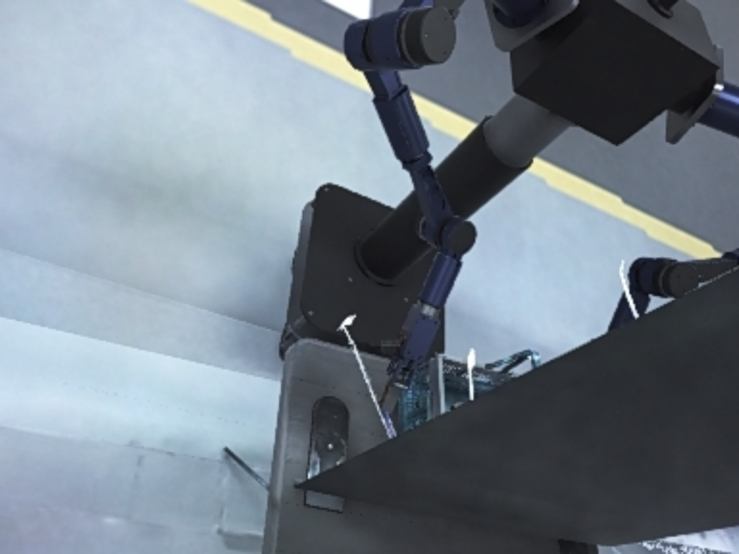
I want the one farther from the camera, the pegboard display at (720, 418) or the spot at pixel (622, 362).
the pegboard display at (720, 418)
I want the one farther from the camera, the spot at pixel (324, 191) or the spot at pixel (476, 170).
the spot at pixel (324, 191)
I want the one farther from the camera, the spot at pixel (445, 31) or the spot at pixel (630, 120).
the spot at pixel (630, 120)
I want the one farther from the camera, the spot at pixel (580, 410) or the spot at pixel (395, 491).
the spot at pixel (395, 491)
How far are the pegboard display at (720, 418) and the spot at pixel (622, 362) from each other?
0.209 metres
